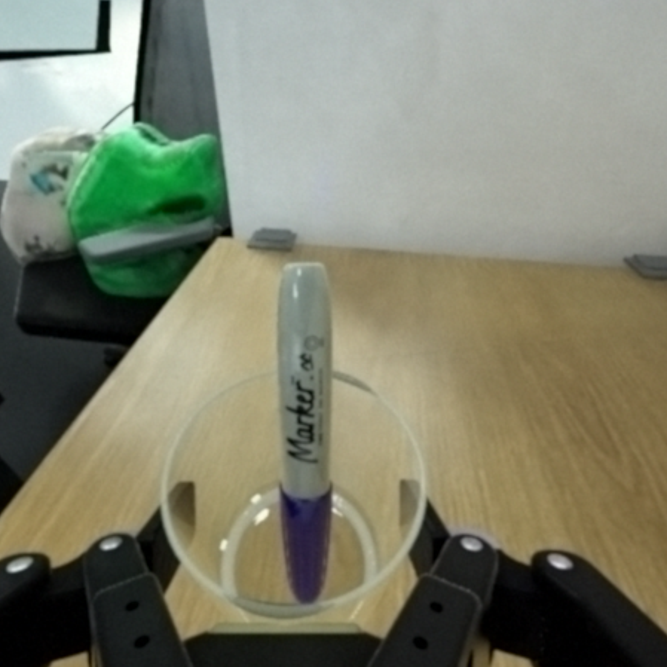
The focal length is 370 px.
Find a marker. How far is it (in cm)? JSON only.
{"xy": [302, 303], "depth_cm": 12.3}
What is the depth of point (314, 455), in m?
0.131
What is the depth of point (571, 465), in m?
0.280
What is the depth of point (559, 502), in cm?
25.8
